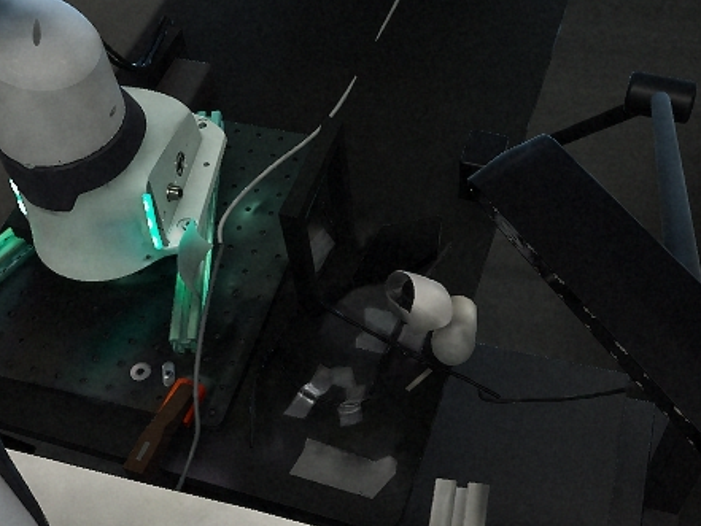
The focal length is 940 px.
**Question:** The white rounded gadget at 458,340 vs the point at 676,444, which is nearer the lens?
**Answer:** The white rounded gadget at 458,340.

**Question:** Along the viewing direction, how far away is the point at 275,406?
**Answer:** 85.1 cm.

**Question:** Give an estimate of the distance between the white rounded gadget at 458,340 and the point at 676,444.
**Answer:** 62.8 cm.

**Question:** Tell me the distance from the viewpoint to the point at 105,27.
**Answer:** 118.5 cm.

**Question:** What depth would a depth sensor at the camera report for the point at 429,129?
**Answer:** 104.3 cm.

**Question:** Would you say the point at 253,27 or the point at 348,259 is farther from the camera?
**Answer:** The point at 253,27.

